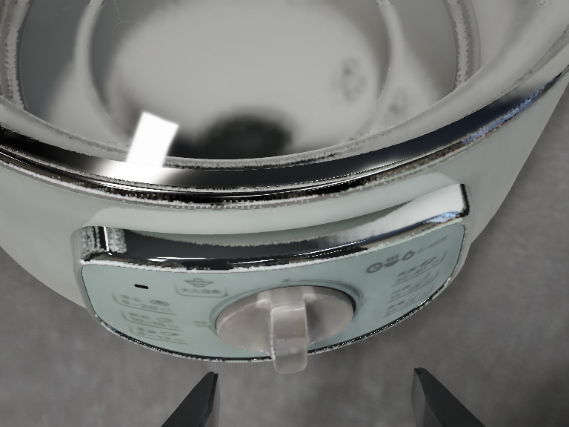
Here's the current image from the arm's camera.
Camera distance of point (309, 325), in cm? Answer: That's 18.5 cm.
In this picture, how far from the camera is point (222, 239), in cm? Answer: Roughly 16.4 cm.
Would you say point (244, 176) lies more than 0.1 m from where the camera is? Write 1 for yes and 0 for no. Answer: 1
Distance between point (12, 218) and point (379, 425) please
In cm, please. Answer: Around 15.8 cm.
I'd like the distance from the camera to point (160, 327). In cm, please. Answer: I'd estimate 20.0 cm.
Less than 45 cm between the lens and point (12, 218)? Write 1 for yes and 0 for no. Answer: 1
